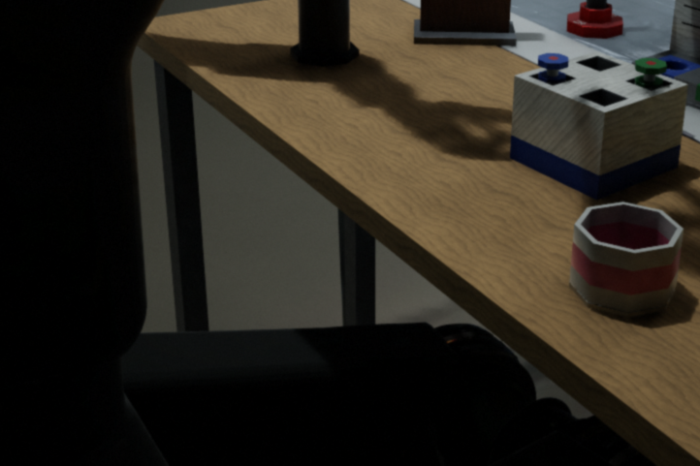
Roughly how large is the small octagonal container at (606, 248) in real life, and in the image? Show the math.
Physical span ≈ 6.3 cm
Edges: (572, 252), (678, 266)
Apparent span = sqrt((678 - 572)^2 + (266 - 252)^2) = 107 px
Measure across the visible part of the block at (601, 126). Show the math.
Physical span ≈ 12.6 cm
Edges: (511, 115), (681, 136)
Apparent span = sqrt((681 - 511)^2 + (136 - 115)^2) = 171 px
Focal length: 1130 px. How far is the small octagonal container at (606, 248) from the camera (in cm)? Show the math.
Depth = focal length * physical span / apparent span = 1130 * 6.3 / 107 = 66.5 cm
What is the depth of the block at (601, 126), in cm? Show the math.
Depth = focal length * physical span / apparent span = 1130 * 12.6 / 171 = 83.3 cm
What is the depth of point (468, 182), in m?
0.821
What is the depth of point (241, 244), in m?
2.242
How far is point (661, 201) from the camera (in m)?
0.801
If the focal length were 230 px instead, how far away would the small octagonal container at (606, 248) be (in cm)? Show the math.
Depth = focal length * physical span / apparent span = 230 * 6.3 / 107 = 13.5 cm
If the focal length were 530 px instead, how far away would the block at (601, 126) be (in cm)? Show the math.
Depth = focal length * physical span / apparent span = 530 * 12.6 / 171 = 39.1 cm
